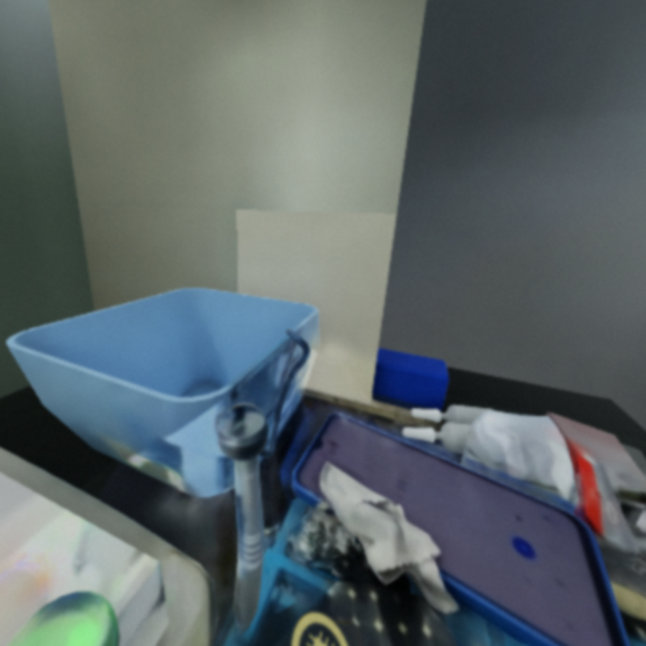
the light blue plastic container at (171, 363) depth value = 271 mm
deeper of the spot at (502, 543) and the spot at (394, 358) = The spot at (394, 358)
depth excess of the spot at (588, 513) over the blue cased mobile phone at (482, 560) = 33 mm
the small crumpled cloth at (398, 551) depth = 160 mm
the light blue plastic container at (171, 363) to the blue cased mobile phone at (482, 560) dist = 267 mm
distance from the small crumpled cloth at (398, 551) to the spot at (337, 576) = 39 mm
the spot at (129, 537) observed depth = 121 mm
